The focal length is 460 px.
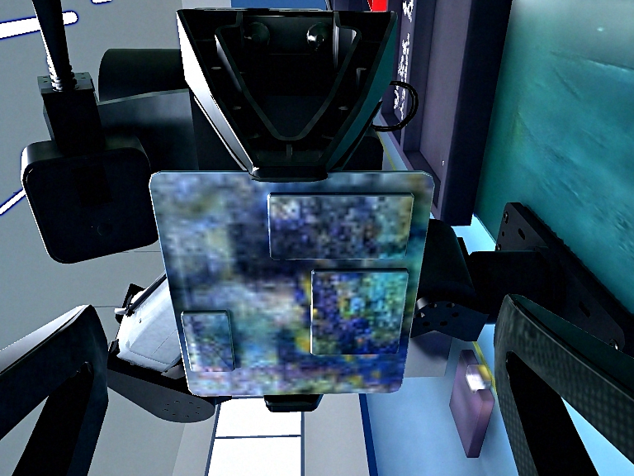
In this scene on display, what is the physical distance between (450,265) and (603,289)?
0.368 feet

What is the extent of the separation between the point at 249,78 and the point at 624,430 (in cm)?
11.9

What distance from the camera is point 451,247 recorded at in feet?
1.178

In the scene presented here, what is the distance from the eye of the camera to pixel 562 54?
386mm

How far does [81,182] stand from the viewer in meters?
0.184

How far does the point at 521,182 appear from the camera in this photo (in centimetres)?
46.3

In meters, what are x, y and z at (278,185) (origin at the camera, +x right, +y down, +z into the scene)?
(-0.008, -0.011, 0.092)

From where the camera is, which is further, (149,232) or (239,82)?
(149,232)

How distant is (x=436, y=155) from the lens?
721 millimetres

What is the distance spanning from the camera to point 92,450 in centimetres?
9.3

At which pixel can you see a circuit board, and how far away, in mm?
[291,267], 103 mm

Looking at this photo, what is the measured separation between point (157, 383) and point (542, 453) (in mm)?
379

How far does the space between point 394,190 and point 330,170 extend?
14 millimetres

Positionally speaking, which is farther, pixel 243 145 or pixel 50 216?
pixel 50 216

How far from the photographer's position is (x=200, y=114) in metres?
0.159

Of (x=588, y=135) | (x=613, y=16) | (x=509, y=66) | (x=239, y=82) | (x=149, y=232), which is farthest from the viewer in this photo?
(x=509, y=66)

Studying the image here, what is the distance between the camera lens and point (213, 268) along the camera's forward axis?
4.04 inches

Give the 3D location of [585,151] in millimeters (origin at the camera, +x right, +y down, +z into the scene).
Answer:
(209, -67, 356)
